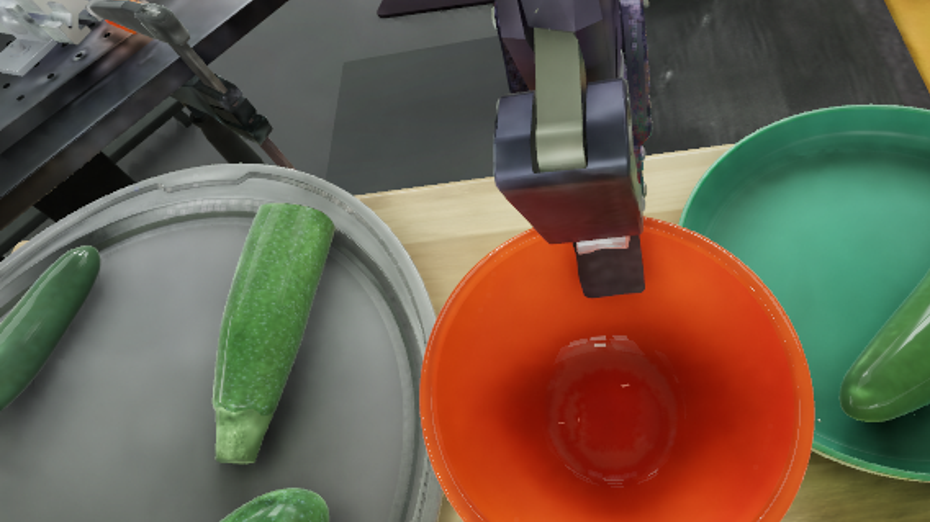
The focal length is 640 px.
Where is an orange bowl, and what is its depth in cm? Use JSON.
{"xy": [701, 437], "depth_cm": 21.1}
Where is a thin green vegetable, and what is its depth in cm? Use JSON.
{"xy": [63, 288], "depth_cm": 35.4}
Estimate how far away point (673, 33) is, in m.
1.489
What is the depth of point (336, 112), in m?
1.546
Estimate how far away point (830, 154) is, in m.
0.336
